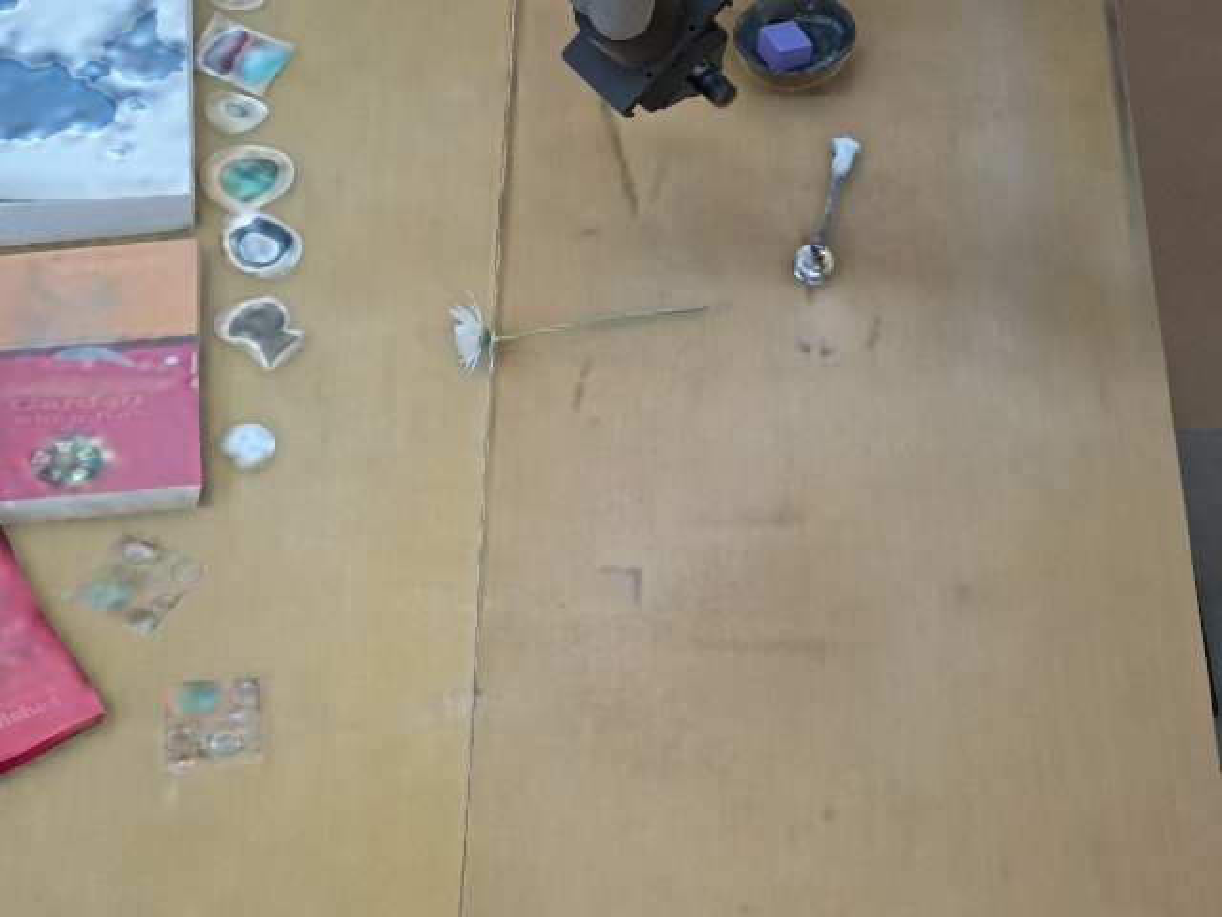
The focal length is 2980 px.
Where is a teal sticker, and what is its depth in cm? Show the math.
Location: (247, 186)
Edge pixels: (200, 177), (293, 177)
Span in pixels = 293 - 200 = 93 px
Physical span ≈ 6.6 cm
Distance = focal length · physical span / span in pixels = 2980 · 6.6 / 93 = 211.5 cm
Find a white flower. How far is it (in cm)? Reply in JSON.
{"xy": [472, 333], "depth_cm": 197.1}
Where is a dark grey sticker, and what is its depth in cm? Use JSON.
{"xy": [252, 325], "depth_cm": 202.8}
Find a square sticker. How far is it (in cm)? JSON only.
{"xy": [237, 58], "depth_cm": 219.7}
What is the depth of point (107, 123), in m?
2.11
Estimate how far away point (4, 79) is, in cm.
214.0
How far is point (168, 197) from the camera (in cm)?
206.6
